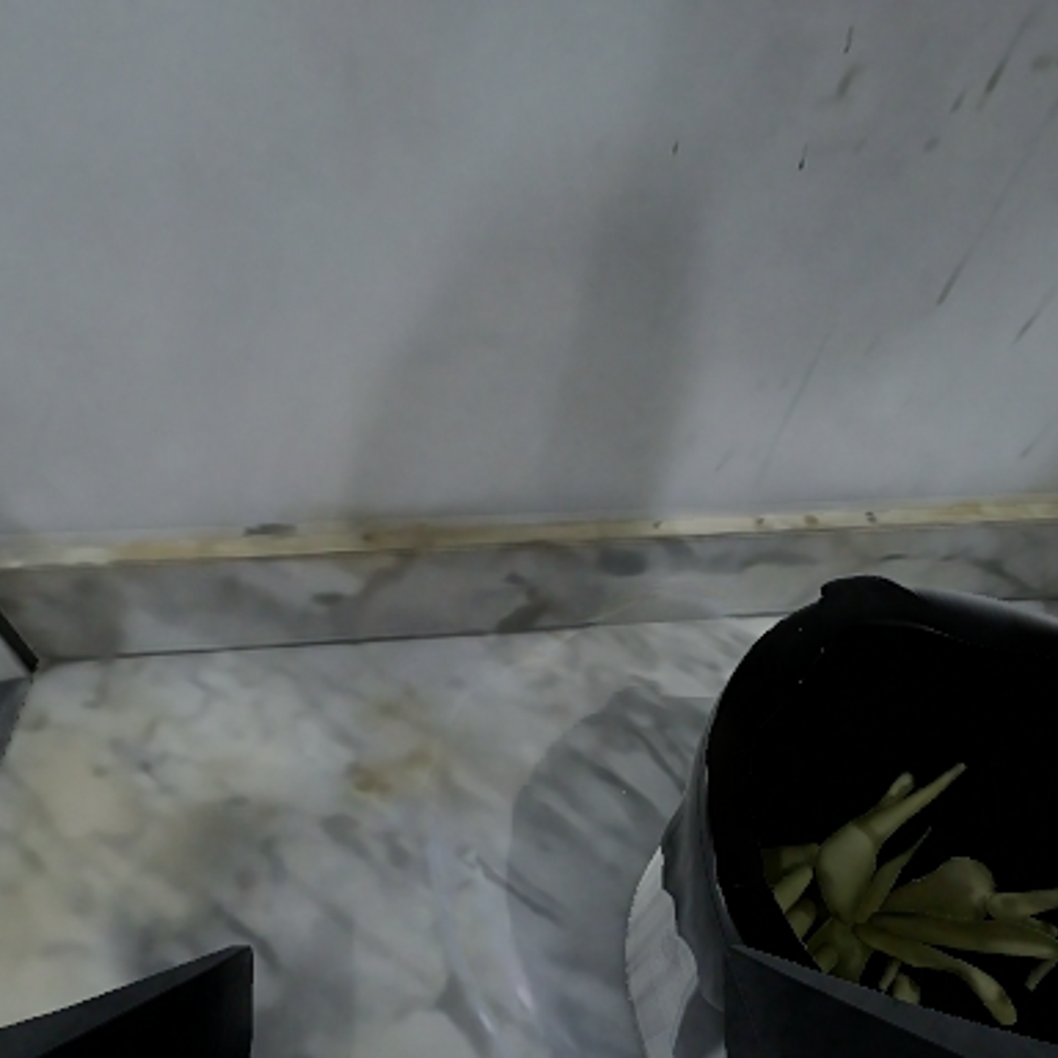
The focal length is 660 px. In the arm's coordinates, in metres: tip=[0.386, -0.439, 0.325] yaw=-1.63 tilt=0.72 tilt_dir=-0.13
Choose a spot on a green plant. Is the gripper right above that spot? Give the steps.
Green plant: at (943, 910)
Spot straight below the gripper: below the image
Error right in the image ≈ 0.242 m
Error up in the image ≈ 0.068 m
Image right, in the arm's axes = (cos(yaw), sin(yaw)) = (cos(-1.63), sin(-1.63)) = (-0.059, -0.998)
Image up, in the arm's axes = (-sin(yaw), cos(yaw)) = (0.998, -0.059)
Move = error right · image right + error up · image up = 0.242 · (-0.059, -0.998) + 0.068 · (0.998, -0.059) = (0.054, -0.246) m
Target = tip + move = (0.386, -0.439) + (0.054, -0.246) = (0.440, -0.685) m
Length of the move = √(0.054² + (-0.246)²) = 0.252 m
Lined up (within 0.02 m)? 0.252 ≥ 0.02, so no
